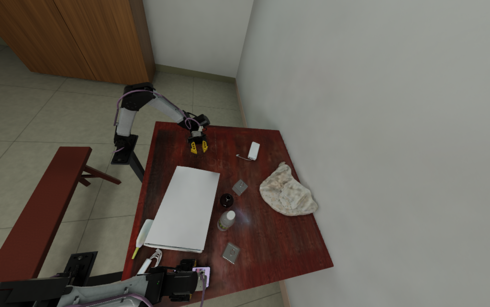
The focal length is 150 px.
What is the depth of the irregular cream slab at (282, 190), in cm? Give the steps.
True size ≈ 31.6 cm
Opposite edges: (270, 175), (303, 214)
Size in the image = sqrt((303 - 270)^2 + (214 - 175)^2) = 51 px
Distance from the camera = focal length * true size / size in the image = 150 * 31.6 / 51 = 92.9 cm
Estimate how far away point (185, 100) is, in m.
2.374
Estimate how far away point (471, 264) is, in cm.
42.4
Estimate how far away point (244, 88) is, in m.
2.429
